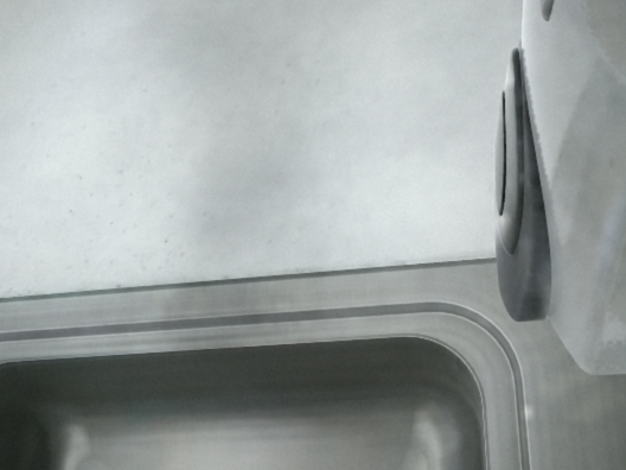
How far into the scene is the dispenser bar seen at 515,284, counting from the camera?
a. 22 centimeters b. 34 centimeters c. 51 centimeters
b. 34 centimeters

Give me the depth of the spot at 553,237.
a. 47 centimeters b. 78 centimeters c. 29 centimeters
c. 29 centimeters

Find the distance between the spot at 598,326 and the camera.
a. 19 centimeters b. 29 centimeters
b. 29 centimeters

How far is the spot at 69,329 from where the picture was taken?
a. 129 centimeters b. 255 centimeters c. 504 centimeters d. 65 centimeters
d. 65 centimeters

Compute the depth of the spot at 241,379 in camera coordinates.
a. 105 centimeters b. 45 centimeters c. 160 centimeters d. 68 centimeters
d. 68 centimeters

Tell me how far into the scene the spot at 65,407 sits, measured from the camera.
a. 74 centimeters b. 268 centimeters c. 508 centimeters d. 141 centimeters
a. 74 centimeters

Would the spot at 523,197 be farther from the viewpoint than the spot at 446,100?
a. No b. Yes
a. No

